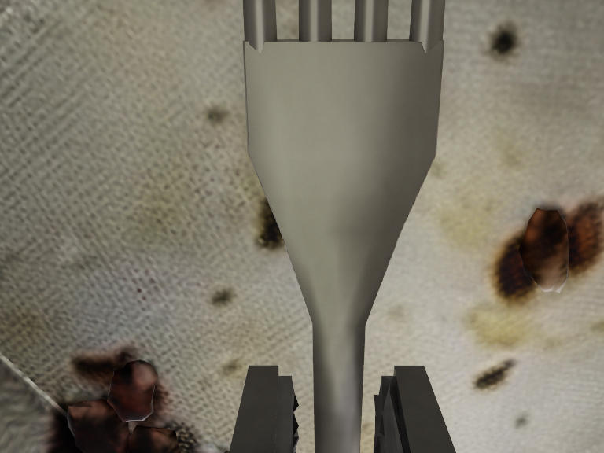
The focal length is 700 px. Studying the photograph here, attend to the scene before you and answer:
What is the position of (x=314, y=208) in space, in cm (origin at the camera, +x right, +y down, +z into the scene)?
(0.2, -0.2, 9.0)

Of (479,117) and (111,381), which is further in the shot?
(111,381)

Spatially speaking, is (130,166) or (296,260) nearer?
(296,260)

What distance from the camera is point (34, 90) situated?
155 mm

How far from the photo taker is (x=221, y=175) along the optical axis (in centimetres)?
16.3

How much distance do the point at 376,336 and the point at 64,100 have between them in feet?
0.314

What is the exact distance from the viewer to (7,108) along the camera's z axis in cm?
15.7

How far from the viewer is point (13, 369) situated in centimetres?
19.1

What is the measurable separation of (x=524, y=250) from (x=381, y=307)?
0.038 m

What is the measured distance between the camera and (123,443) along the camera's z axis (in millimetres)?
199

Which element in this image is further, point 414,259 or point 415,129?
point 414,259

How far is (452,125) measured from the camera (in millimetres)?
155

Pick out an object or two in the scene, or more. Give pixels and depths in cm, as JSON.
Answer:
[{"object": "metal fork", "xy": [351, 101], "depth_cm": 8.5}]

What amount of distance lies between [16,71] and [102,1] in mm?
26

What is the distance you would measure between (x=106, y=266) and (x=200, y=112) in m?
0.048

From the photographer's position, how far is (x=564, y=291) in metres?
0.174

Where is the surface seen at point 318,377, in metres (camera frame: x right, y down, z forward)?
(0.002, 0.021, 0.095)

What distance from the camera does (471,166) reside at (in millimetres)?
159
